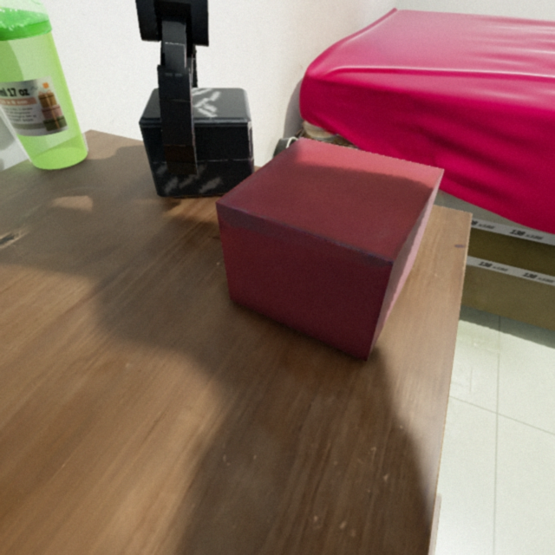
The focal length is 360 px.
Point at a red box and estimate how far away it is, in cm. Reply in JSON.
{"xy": [342, 215], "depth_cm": 20.8}
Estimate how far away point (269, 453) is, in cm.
19.6
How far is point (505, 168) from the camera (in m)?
0.893
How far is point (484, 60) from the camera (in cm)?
108.8
